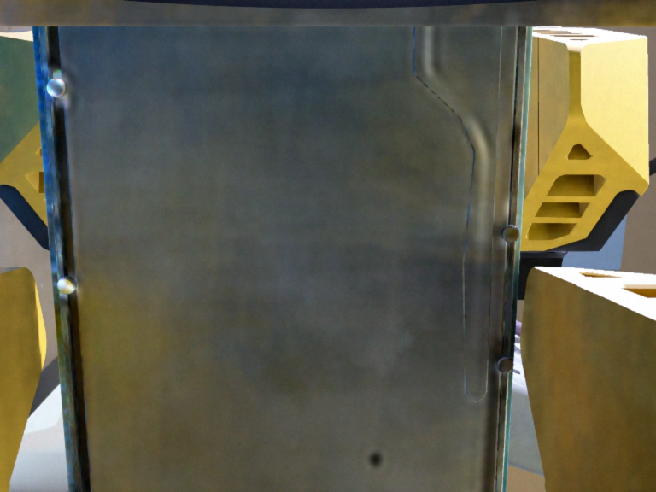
[request] How far away from the viewer does the spot at column 73, row 301 sit? [centimeters]
[reply] 10.5 centimetres
[request] Now find how far the spot at column 73, row 301 is from the spot at column 438, row 356. [centimeters]
[reply] 5.3 centimetres
[request] How do the spot at column 593, row 125 and the spot at column 116, row 278 compare, which is closer to the camera?
[reply] the spot at column 116, row 278
[request] How far away from the viewer does the spot at column 438, row 356 sit? [centimeters]
[reply] 10.6 centimetres
[request] Find the distance between the spot at column 275, row 412 and the camera. [centimeters]
[reply] 10.7 centimetres
[request] Depth estimate for the spot at column 576, row 96, please. [centimeters]
[reply] 13.6 centimetres
[request] Taking 5 centimetres as the threshold, is the spot at column 319, row 308 beyond it from the camera? Answer yes or no.
[reply] yes
